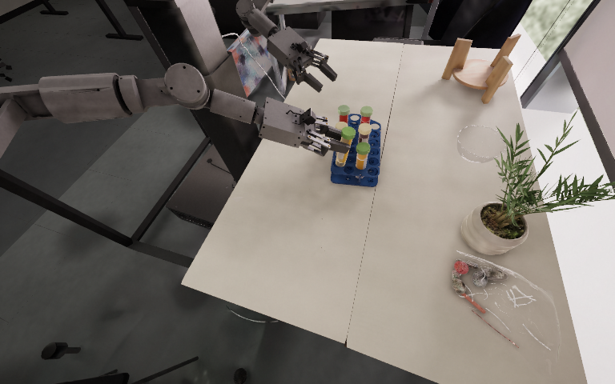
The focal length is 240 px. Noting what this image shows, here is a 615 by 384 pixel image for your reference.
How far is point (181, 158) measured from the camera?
1.889 m

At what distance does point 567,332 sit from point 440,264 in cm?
23.5

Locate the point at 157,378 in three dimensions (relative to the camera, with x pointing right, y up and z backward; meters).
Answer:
(-0.705, -0.878, -1.111)

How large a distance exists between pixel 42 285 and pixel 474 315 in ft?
7.084

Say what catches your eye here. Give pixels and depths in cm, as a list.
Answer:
- clear bowl [476,142]: 70.6 cm
- green plant [497,234]: 48.4 cm
- clear plastic bag [528,327]: 42.6 cm
- wooden stand [478,68]: 83.7 cm

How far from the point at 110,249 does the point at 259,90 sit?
1754 mm

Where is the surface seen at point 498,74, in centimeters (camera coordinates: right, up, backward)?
(59.0, 36.5, -73.1)

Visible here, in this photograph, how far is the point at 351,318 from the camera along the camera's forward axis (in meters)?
0.493

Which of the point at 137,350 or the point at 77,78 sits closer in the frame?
the point at 77,78

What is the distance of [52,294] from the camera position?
1.378m

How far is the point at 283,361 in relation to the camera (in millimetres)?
1105

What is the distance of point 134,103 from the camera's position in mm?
398

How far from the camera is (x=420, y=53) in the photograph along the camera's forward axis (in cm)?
100.7

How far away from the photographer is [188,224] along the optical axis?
1551mm

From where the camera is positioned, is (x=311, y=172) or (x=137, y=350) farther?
(x=137, y=350)

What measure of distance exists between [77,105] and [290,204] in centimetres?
45.7

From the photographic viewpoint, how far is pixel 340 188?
26.44 inches
